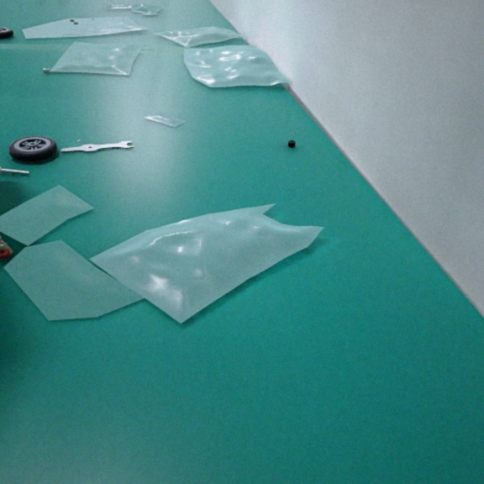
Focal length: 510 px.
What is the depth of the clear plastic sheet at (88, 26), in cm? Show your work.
True size: about 16.5 cm
Edge pixels: (21, 30), (137, 24)
Size in the image = sqrt((137 - 21)^2 + (30 - 24)^2) = 116 px
Depth = focal length * true size / size in the image = 510 * 16.5 / 116 = 72.5 cm
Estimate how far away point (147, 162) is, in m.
0.417
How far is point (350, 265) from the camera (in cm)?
32.1
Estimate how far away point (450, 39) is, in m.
0.299
